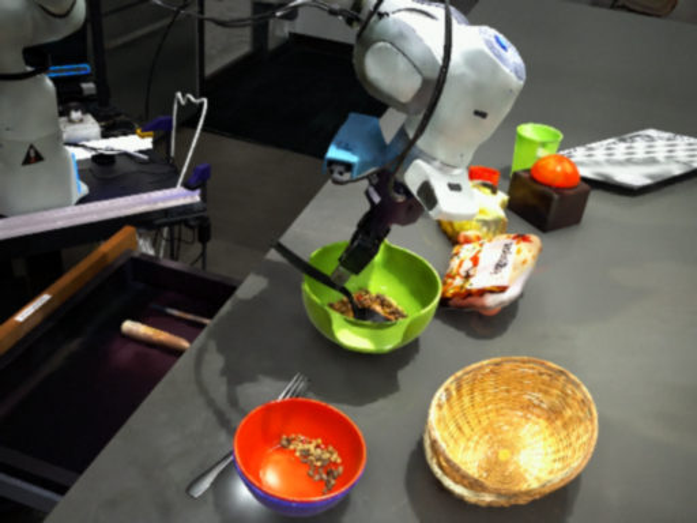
Determine whether the dark box seen at (x=560, y=194) or the tan wicker basket seen at (x=436, y=469) is closer to the camera.
=> tan wicker basket
Determine whether the surface at (x=135, y=277) or the surface at (x=33, y=350) is closer to the camera.
=> surface at (x=33, y=350)
Determine whether the green bowl seen at (x=403, y=286) or the red bowl seen at (x=320, y=421) is closer to the camera.
=> red bowl
Determine whether the surface at (x=89, y=354) or the surface at (x=512, y=89) is closer to the camera.
=> surface at (x=512, y=89)
Determine whether the surface at (x=629, y=157) or the black utensil seen at (x=292, y=258) is closer to the camera.
=> black utensil seen at (x=292, y=258)
Determine whether the surface at (x=297, y=390) or the surface at (x=470, y=293) is closer to the camera.
=> surface at (x=297, y=390)
What distance separates the tan wicker basket seen at (x=436, y=469) from the black utensil seen at (x=292, y=258)? Report lengths in centimeters. Just the number.
=> 34.4
